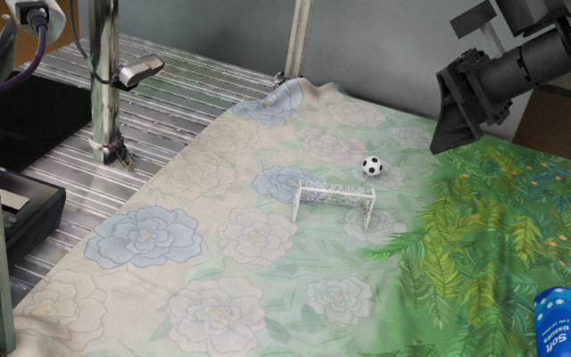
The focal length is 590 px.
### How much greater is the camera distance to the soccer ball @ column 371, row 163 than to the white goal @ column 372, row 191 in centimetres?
13.4

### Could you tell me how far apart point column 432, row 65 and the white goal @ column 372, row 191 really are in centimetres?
47.6

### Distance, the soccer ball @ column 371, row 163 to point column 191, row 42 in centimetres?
61.6

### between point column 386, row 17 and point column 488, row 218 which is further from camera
point column 386, row 17

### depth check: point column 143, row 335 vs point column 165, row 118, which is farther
point column 165, row 118

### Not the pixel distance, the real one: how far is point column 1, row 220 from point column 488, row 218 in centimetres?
71.7

